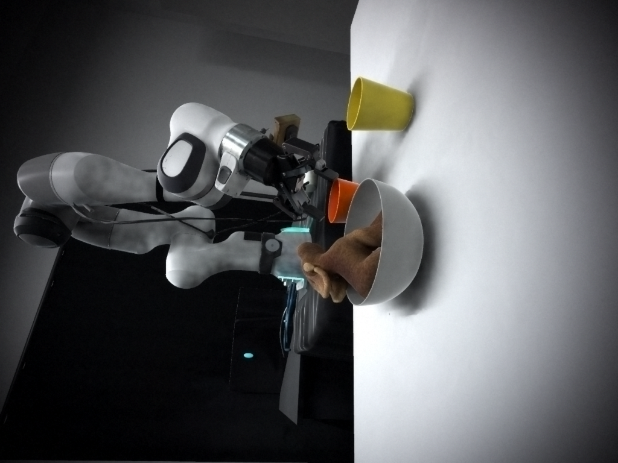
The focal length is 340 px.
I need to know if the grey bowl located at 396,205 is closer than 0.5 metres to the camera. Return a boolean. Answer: true
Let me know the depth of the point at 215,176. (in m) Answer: About 0.661 metres.
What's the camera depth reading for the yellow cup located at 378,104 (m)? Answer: The camera is 0.486 metres from the yellow cup located at 378,104.
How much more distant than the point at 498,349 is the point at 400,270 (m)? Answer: The point at 400,270 is 0.108 metres farther back.
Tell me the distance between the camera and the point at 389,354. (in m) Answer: Maybe 0.494 metres.
